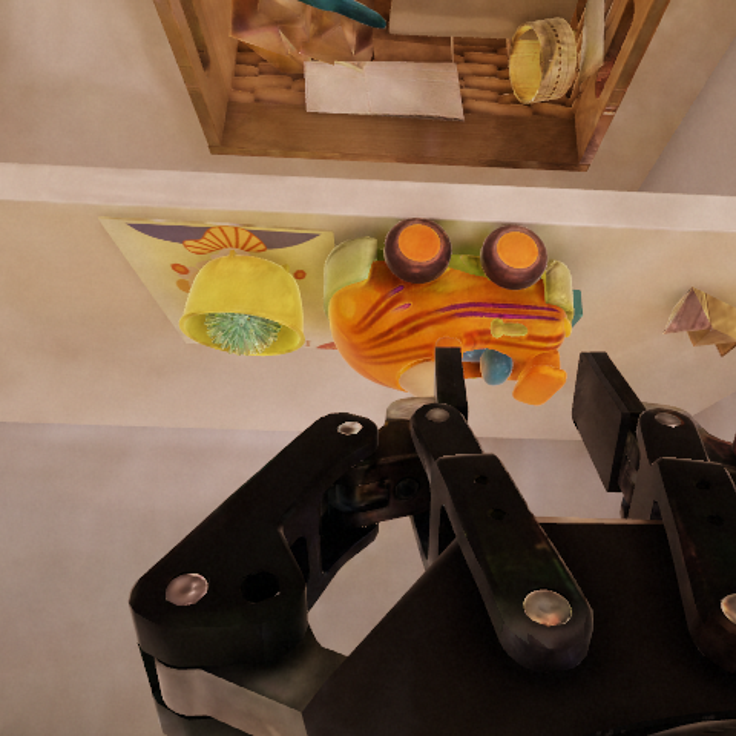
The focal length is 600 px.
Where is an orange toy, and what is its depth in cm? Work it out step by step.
Pixel: (453, 305)
Edge pixels: (323, 300), (579, 319)
Size in pixels = sqrt((579 - 323)^2 + (319 - 300)^2) = 257 px
Real size ≈ 12.3 cm
Depth = focal length * real size / size in pixels = 600 * 12.3 / 257 = 28.7 cm
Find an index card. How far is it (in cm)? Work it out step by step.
Pixel: (338, 94)
Edge pixels: (305, 87), (459, 92)
Size in pixels = sqrt((459 - 305)^2 + (92 - 87)^2) = 154 px
Real size ≈ 12.1 cm
Depth = focal length * real size / size in pixels = 600 * 12.1 / 154 = 47.1 cm
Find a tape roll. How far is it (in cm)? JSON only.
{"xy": [558, 68], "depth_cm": 42.8}
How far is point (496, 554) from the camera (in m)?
0.085
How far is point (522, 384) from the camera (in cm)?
29.2
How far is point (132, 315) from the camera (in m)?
0.371
